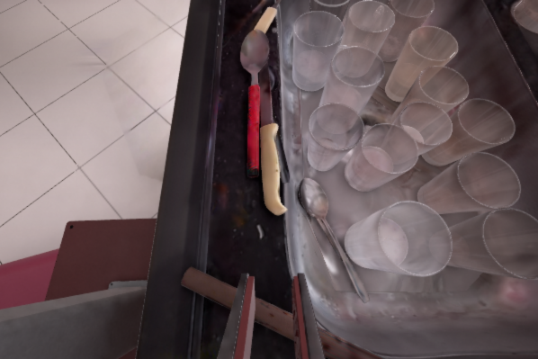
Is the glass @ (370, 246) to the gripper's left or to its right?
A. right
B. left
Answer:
A. right
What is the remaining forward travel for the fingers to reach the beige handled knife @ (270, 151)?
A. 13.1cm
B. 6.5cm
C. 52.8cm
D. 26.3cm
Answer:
A. 13.1cm
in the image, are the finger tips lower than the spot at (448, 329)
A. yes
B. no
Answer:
B. no
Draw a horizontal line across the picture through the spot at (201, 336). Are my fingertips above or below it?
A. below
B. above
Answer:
B. above
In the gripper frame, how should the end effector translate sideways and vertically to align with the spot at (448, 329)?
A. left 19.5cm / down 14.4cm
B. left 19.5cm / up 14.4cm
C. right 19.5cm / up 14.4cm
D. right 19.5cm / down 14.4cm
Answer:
D. right 19.5cm / down 14.4cm
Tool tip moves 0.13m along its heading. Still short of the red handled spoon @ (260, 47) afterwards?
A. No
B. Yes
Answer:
B. Yes
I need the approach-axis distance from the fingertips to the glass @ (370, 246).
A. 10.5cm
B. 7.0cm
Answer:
A. 10.5cm
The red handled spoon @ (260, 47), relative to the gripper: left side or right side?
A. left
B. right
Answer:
A. left
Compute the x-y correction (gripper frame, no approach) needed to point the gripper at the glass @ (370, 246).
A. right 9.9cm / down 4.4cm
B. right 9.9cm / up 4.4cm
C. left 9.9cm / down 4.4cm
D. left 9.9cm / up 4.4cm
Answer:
A. right 9.9cm / down 4.4cm
